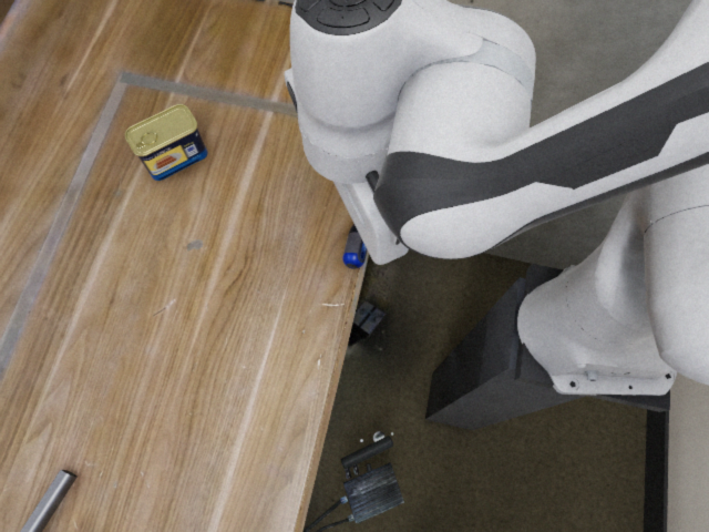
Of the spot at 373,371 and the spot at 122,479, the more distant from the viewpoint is the spot at 373,371.
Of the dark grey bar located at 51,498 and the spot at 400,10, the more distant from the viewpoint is the dark grey bar located at 51,498.
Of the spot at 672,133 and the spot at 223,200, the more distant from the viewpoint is the spot at 223,200.
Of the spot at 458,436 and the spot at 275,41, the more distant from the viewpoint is the spot at 458,436.
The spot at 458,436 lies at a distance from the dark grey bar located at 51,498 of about 113.5 cm.
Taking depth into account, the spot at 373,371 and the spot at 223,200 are 92.3 cm apart.
